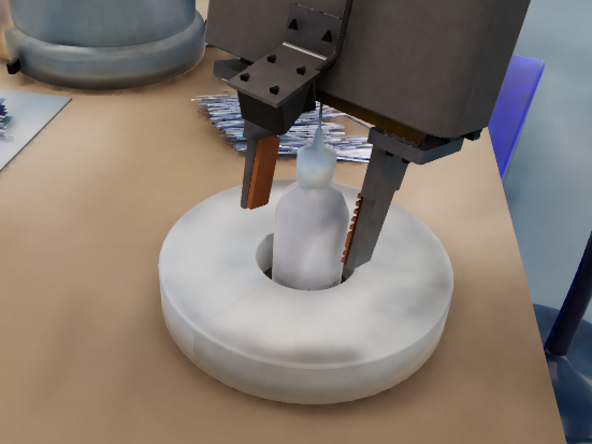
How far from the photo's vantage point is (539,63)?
1.684 metres

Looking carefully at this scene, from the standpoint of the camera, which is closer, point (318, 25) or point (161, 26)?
point (318, 25)

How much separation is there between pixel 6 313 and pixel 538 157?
75.31 inches

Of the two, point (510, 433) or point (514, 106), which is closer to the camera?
point (510, 433)

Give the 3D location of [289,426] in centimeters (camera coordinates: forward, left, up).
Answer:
(29.1, 0.3, -9.0)

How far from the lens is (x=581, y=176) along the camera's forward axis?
193.4 cm

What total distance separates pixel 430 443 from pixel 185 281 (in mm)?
138

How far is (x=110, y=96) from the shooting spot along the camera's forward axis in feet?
1.781

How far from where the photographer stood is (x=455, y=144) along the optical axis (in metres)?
0.279

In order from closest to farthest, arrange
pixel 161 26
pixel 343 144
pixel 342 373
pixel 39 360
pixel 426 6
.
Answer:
pixel 426 6
pixel 342 373
pixel 39 360
pixel 343 144
pixel 161 26

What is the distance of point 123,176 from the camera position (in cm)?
44.6

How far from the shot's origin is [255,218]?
372 millimetres

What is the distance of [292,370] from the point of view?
11.30 inches

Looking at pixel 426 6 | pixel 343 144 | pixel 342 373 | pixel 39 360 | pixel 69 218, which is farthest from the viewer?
pixel 343 144

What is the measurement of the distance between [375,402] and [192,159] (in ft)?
0.774

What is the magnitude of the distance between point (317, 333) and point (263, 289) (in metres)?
0.038

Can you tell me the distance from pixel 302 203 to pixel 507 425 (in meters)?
0.138

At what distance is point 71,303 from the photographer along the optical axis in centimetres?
34.5

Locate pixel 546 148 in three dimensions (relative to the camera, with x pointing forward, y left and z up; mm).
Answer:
(2060, -780, 228)

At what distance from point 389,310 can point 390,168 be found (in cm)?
7.4

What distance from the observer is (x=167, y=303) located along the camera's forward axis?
1.049 feet

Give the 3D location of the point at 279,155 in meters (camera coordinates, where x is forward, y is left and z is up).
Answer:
(0.481, 0.012, 0.049)
